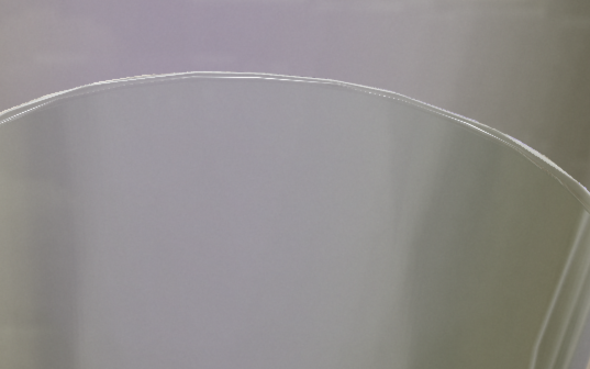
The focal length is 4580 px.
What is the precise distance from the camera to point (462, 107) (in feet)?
1.659

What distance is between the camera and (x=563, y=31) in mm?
501

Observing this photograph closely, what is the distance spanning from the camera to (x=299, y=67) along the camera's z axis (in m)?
0.503

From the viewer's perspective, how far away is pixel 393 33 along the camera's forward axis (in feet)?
1.645

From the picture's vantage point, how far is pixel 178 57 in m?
0.503

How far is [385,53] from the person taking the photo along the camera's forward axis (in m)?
0.503
